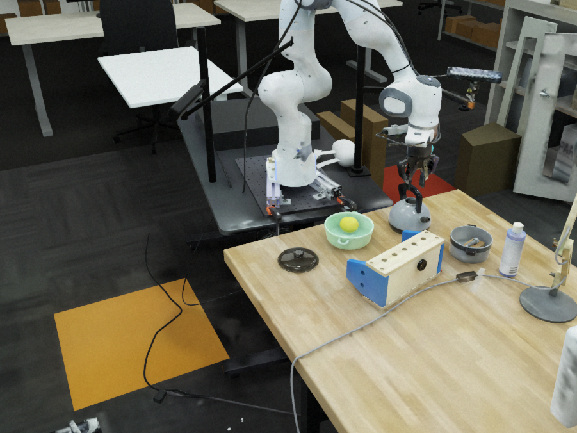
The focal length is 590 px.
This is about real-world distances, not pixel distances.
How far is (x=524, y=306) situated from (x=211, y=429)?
1.220m

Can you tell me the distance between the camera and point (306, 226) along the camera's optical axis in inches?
81.29

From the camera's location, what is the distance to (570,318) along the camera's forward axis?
4.971 feet

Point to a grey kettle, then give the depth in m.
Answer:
[406,220], 1.849 m

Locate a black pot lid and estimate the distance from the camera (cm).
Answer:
(286, 261), 172.8 cm

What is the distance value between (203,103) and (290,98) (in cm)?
33.5

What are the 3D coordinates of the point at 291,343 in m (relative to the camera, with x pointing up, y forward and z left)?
(-0.315, 1.457, -0.007)

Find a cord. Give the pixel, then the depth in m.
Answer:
[461, 278], 1.654 m

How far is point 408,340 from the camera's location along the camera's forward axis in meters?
1.463

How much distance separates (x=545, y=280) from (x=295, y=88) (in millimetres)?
942

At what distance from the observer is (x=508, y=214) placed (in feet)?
11.352

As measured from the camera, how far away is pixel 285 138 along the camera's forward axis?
6.428ft

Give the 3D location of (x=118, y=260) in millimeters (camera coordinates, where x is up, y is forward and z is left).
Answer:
(-228, 3081, 886)

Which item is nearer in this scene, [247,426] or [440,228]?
[440,228]

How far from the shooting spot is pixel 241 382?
235.6 centimetres

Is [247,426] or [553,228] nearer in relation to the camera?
[247,426]

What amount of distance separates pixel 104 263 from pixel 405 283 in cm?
194.4

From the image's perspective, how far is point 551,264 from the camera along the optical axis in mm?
1735

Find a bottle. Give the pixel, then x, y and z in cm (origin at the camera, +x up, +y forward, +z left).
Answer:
(505,268), at (-14.8, 167.0, -62.2)

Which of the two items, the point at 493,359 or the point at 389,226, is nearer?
the point at 493,359

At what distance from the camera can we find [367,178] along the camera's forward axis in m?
2.213
